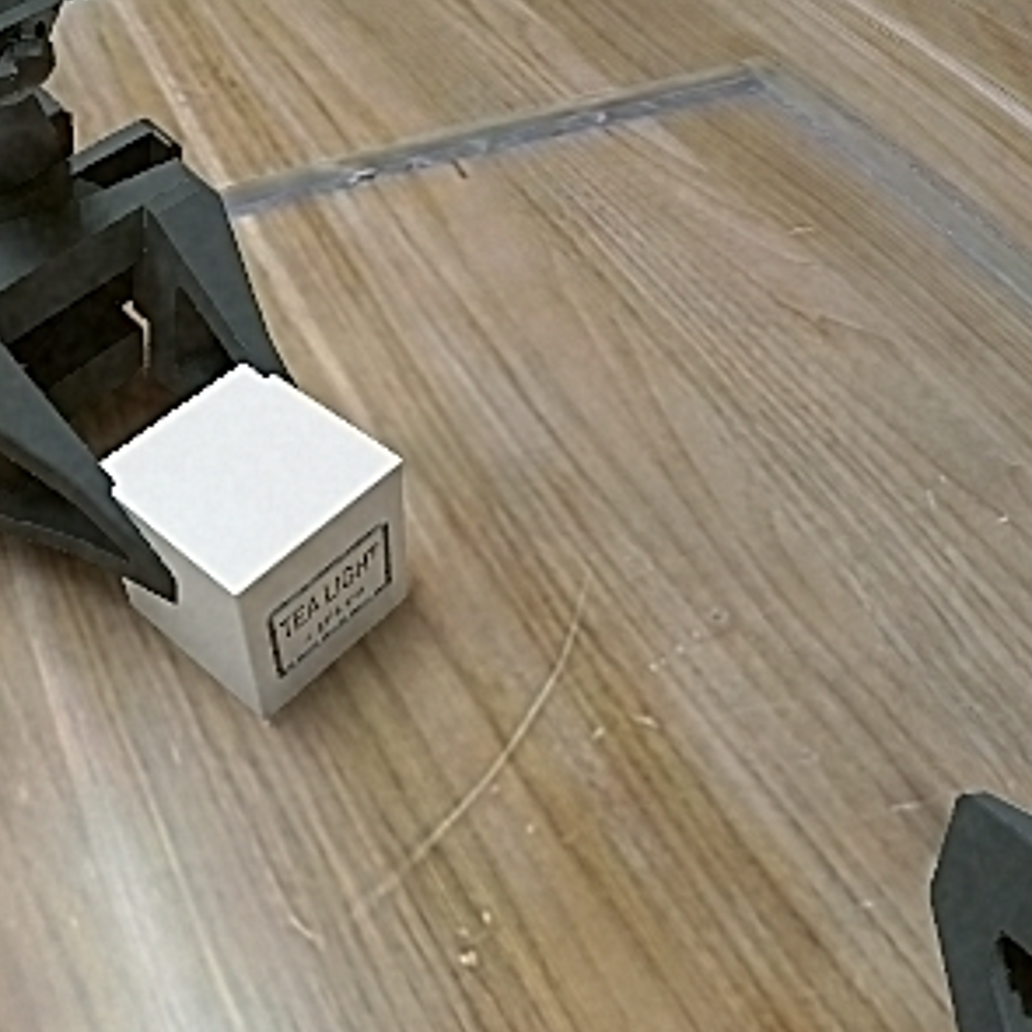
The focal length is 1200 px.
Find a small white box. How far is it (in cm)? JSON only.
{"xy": [316, 557], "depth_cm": 26.1}
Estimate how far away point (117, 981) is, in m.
0.233
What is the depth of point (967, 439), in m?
0.347
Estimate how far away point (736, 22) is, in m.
0.537
